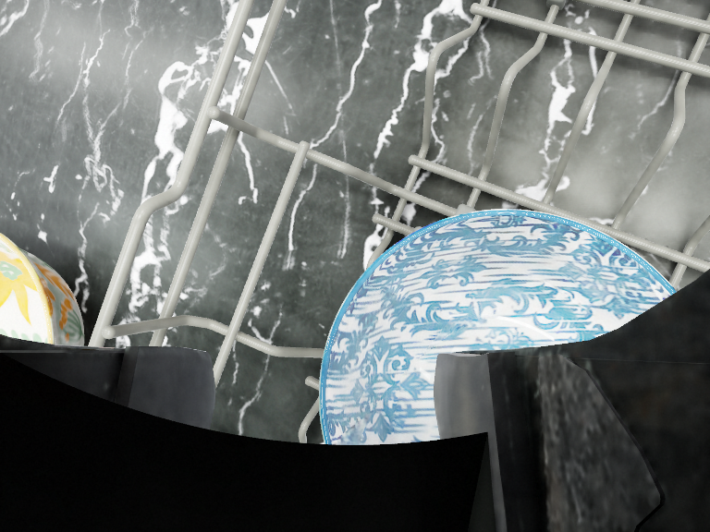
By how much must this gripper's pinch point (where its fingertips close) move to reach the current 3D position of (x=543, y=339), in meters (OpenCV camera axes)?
(0.076, 0.013, 0.089)

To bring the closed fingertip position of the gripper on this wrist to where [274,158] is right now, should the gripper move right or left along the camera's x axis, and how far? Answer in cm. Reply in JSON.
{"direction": "left", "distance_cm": 3.7}

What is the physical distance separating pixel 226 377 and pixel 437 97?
0.177m

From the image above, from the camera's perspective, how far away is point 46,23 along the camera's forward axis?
32.2 centimetres

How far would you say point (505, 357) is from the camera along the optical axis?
79 mm

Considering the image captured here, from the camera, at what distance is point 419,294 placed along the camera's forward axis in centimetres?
20.2

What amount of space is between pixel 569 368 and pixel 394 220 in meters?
0.187

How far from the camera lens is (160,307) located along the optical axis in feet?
0.976

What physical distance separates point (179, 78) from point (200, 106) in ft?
0.069

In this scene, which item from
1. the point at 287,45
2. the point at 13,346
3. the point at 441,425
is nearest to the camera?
the point at 13,346

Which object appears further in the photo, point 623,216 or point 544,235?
point 623,216

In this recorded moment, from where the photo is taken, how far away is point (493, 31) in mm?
244

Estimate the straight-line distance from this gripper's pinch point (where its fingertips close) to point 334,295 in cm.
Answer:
15.0

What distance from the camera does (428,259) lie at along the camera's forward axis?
0.621 ft

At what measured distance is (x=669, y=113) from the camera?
222 mm

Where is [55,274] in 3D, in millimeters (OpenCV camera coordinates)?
(-157, 5, 282)

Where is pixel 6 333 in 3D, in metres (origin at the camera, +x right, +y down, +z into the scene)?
(-0.203, 0.040, 0.315)

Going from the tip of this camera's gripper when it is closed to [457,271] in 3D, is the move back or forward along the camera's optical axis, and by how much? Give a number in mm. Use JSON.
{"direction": "forward", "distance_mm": 84}

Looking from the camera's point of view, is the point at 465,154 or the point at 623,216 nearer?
the point at 623,216

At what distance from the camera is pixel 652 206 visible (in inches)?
8.83

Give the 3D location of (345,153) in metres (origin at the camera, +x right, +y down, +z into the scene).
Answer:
(-0.005, -0.055, 0.265)

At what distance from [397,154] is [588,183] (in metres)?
0.086

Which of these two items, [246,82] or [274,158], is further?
[274,158]

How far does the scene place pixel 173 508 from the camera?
0.019 m

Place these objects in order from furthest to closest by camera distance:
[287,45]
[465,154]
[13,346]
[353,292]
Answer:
[287,45] > [465,154] > [353,292] > [13,346]

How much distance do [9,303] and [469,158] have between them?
27.1 cm

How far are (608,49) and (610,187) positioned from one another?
56mm
